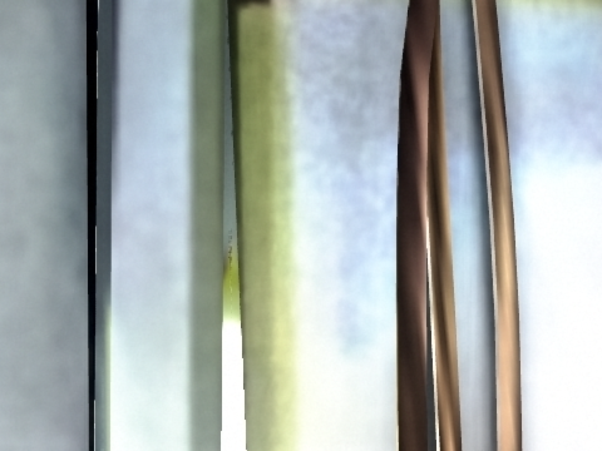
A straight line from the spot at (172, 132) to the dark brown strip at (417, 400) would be 12.0cm long.
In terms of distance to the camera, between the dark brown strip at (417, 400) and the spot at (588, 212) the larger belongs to the spot at (588, 212).
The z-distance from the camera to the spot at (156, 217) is 20.7cm.
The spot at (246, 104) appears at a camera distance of 21.5cm.
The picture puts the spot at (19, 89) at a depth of 22.4cm.
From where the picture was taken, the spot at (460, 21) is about 23.2cm away.
